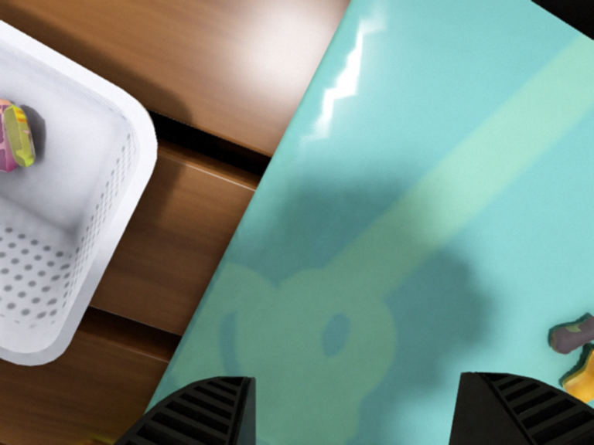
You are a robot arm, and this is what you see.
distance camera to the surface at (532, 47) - 13 centimetres
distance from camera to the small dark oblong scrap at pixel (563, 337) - 15 centimetres
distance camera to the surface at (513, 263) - 15 centimetres
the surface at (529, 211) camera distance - 14 centimetres
